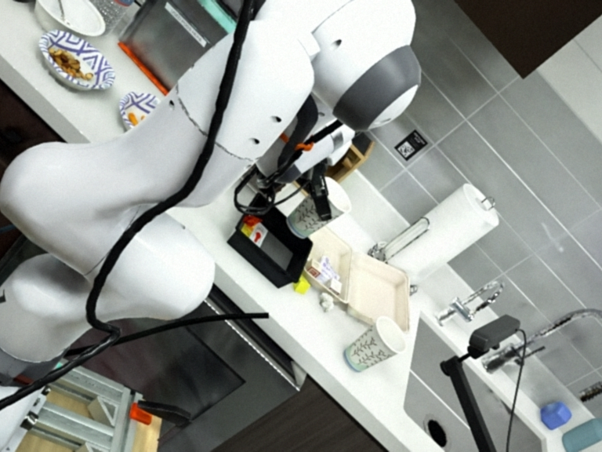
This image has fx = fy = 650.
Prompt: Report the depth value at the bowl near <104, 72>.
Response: about 1.35 m

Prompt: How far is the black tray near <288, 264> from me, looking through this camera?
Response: about 1.45 m

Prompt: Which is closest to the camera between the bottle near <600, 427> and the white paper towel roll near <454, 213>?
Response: the white paper towel roll

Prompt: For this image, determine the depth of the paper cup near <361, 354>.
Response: about 1.34 m

